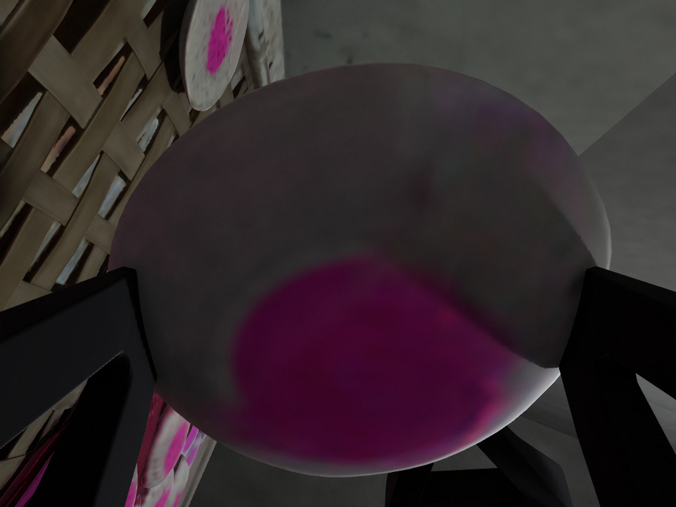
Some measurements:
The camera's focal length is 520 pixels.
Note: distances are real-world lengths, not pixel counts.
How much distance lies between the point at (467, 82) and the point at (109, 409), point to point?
6.3 cm
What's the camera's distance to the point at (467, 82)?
6.6 cm
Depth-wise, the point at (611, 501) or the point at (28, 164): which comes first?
the point at (611, 501)
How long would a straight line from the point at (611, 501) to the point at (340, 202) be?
5.3 cm
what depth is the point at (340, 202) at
6.4 cm
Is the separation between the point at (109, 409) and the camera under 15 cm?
yes
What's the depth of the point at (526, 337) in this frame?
7.6 cm
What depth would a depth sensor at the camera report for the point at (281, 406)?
8.2 cm
